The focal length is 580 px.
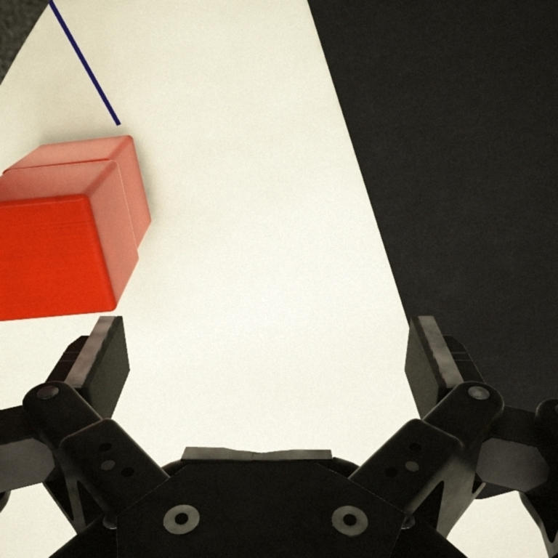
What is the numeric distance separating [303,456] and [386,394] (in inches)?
10.30

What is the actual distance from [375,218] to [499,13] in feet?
0.372

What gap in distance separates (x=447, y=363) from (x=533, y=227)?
19.8 centimetres

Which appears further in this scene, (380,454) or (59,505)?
(59,505)

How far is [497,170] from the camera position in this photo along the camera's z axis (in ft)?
0.994

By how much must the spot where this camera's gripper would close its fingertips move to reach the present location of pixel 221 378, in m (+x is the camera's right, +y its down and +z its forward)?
(-0.033, 0.050, 0.169)

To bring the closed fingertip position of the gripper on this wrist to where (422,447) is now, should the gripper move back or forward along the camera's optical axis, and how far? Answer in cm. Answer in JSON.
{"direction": "back", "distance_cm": 8.0}

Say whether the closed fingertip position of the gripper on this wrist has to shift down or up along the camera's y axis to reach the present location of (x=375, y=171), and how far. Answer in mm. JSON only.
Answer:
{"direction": "up", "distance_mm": 70}

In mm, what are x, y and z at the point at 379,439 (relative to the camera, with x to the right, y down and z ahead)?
(68, 109, 389)

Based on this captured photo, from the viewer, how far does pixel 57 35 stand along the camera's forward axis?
27.2 cm

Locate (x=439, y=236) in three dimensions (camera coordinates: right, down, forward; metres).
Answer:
(0.089, -0.024, 0.320)

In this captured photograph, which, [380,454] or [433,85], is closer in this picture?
[380,454]

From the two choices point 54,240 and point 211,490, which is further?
point 54,240

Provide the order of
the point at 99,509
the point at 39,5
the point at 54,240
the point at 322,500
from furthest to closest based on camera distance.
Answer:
1. the point at 39,5
2. the point at 54,240
3. the point at 99,509
4. the point at 322,500

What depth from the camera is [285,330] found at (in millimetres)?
349

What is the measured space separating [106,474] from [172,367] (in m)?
0.254

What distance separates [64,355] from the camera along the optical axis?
16.2 cm

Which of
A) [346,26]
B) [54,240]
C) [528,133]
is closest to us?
[54,240]

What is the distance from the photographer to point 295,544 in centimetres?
9.4

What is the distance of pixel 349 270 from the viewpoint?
331 millimetres

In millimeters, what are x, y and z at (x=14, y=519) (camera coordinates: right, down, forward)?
(-192, 175, 419)

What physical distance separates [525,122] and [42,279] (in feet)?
0.790

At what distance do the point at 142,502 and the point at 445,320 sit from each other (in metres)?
0.273

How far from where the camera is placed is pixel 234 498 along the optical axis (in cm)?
10.2

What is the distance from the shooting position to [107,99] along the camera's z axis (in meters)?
0.286

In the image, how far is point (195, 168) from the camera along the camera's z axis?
0.302m

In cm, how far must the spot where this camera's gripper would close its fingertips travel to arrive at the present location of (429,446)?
8.9
